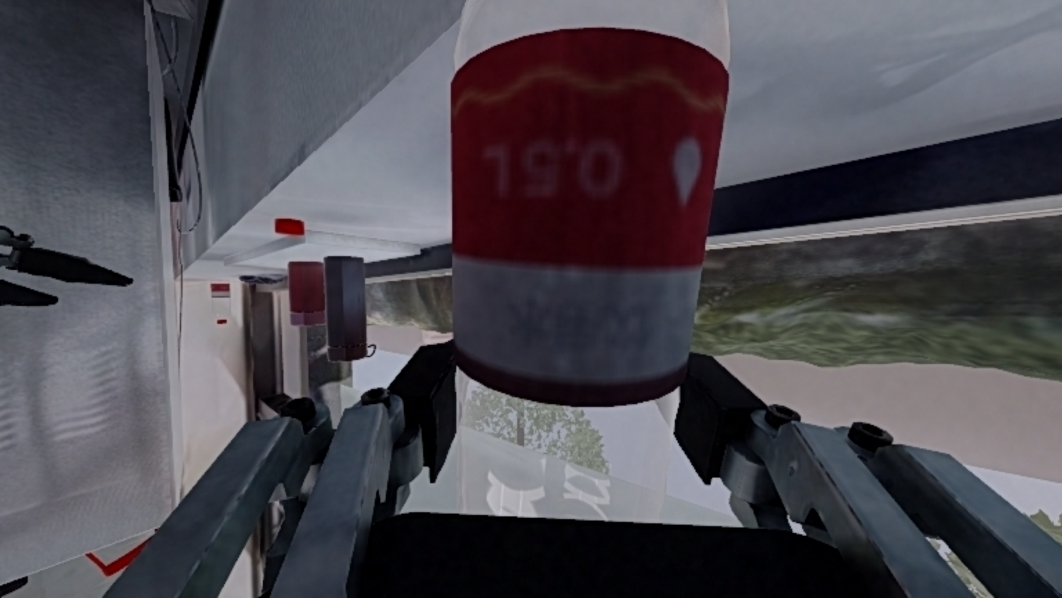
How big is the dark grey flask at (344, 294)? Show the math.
True span ≈ 17.0 cm
Edges: (343, 256), (347, 345)
Span in the image = sqrt((347 - 343)^2 + (345 - 256)^2) = 89 px
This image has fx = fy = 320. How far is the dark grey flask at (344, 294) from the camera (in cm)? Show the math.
Distance = focal length * true span / span in the image = 320 * 17.0 / 89 = 61.1 cm
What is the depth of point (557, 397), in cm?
6.1
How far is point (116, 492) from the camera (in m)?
0.48
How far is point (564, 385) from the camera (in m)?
0.06
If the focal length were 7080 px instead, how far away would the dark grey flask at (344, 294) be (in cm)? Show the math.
Distance = focal length * true span / span in the image = 7080 * 17.0 / 89 = 1352.4 cm
